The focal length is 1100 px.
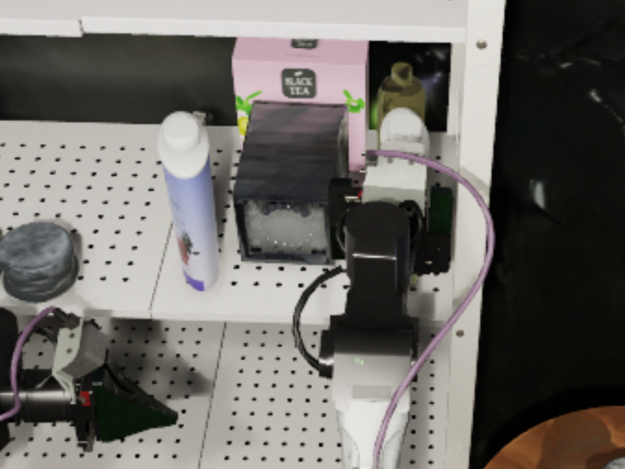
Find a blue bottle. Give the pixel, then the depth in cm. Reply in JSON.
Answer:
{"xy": [193, 210], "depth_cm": 119.3}

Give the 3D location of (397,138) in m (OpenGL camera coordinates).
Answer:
(0.090, 0.101, -1.158)

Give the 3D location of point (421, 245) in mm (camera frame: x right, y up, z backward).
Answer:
(107, -11, -1077)

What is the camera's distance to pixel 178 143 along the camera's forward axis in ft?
3.83

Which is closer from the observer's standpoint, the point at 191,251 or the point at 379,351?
the point at 379,351

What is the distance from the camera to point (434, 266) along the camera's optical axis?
111.5cm

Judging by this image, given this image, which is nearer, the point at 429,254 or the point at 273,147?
the point at 429,254

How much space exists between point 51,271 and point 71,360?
0.581ft

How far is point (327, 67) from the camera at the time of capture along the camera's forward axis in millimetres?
1313

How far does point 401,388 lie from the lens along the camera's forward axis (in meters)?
0.93

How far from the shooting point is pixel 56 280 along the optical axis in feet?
4.19

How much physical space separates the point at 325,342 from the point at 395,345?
0.211ft

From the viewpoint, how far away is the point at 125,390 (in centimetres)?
120.9

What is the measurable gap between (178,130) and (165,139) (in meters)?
0.02

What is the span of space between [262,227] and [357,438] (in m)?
0.41

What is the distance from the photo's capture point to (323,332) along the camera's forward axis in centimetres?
97.5

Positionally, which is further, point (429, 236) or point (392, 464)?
point (429, 236)

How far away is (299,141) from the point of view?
1305 millimetres
